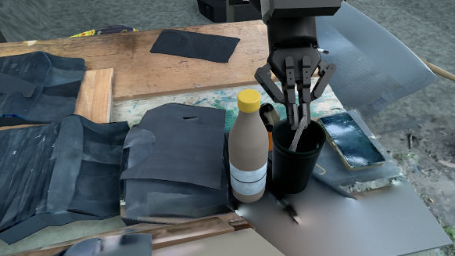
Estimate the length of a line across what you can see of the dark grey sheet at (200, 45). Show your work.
Actual span ~ 23.2 cm
Endpoints: (156, 39), (233, 51)
Apparent span = sqrt((233 - 156)**2 + (51 - 39)**2) = 78 px
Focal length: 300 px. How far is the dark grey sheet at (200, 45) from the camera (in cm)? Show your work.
Distance from the camera = focal length * actual span / apparent span = 300 * 23.2 / 78 = 89.2 cm
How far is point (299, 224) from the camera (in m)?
0.518
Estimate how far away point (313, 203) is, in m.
0.544
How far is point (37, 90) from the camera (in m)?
0.673
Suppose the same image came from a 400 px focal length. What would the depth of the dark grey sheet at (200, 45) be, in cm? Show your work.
Distance from the camera = focal length * actual span / apparent span = 400 * 23.2 / 78 = 119.0 cm
